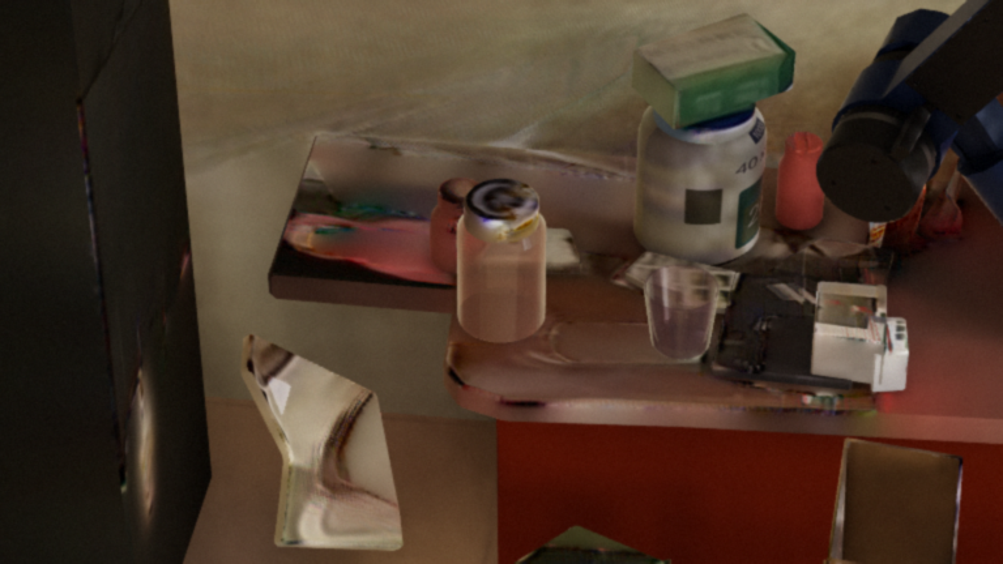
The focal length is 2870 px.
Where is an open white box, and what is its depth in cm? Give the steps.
Location: (841, 346)
Edge pixels: (813, 329), (886, 335)
Size in pixels = √((886 − 813)² + (335 − 329)²) = 73 px
Real size ≈ 6.8 cm
Distance from the camera = focal length × real size / size in pixels = 2870 × 6.8 / 73 = 267.3 cm
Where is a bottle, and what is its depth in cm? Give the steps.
Location: (517, 268)
Edge pixels: (457, 278), (545, 278)
Size in pixels = 545 − 457 = 88 px
Real size ≈ 8.5 cm
Distance from the camera = focal length × real size / size in pixels = 2870 × 8.5 / 88 = 277.2 cm
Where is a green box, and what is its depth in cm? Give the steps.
Location: (721, 62)
Edge pixels: (640, 94), (787, 45)
Size in pixels = √((787 − 640)² + (94 − 45)²) = 155 px
Real size ≈ 15.2 cm
Distance from the camera = focal length × real size / size in pixels = 2870 × 15.2 / 155 = 281.4 cm
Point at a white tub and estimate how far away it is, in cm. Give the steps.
Location: (721, 226)
Edge pixels: (636, 181), (762, 187)
Size in pixels = √((762 − 636)² + (187 − 181)²) = 126 px
Real size ≈ 12.5 cm
Distance from the camera = focal length × real size / size in pixels = 2870 × 12.5 / 126 = 284.7 cm
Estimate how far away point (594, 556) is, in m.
2.771
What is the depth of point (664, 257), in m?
2.853
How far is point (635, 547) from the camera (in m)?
2.910
